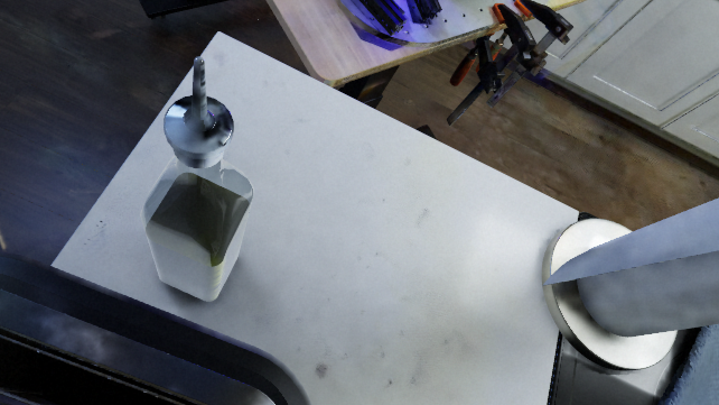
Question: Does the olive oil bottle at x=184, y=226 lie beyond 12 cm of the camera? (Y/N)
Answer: Y

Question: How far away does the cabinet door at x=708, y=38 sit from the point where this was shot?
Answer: 156.7 cm

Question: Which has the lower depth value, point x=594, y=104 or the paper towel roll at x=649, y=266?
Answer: the paper towel roll at x=649, y=266

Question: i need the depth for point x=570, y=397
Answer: 51.8 cm

